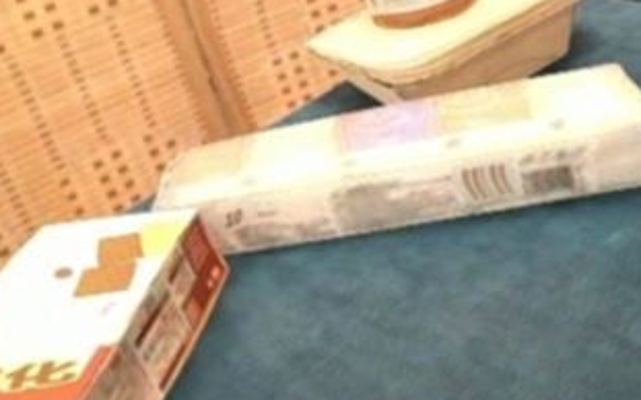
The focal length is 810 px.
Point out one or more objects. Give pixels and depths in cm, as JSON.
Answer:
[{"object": "long white package", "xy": [485, 170], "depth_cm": 44.2}, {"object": "cream container", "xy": [528, 52], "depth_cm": 58.5}]

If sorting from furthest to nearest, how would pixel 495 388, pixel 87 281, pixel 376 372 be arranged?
pixel 87 281
pixel 376 372
pixel 495 388

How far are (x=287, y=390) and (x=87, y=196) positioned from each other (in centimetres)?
55.4

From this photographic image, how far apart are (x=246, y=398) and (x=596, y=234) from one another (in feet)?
0.64

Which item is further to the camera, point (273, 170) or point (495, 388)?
point (273, 170)

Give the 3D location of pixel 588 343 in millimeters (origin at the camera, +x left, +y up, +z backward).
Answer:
(-116, -62, -352)

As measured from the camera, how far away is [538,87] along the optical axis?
1.588 feet

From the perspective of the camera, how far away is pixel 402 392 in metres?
0.36

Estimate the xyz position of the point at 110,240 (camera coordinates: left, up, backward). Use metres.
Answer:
(0.118, -0.022, -0.458)

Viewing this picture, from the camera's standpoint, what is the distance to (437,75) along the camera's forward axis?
1.739 ft

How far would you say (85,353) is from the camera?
1.207 ft

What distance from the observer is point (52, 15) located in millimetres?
800

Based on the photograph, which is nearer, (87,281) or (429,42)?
(87,281)

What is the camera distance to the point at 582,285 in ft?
1.26

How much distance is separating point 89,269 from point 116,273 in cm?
2.1

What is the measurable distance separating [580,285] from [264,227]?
18.7 centimetres

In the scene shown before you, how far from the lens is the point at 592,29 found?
641mm

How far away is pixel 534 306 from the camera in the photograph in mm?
381
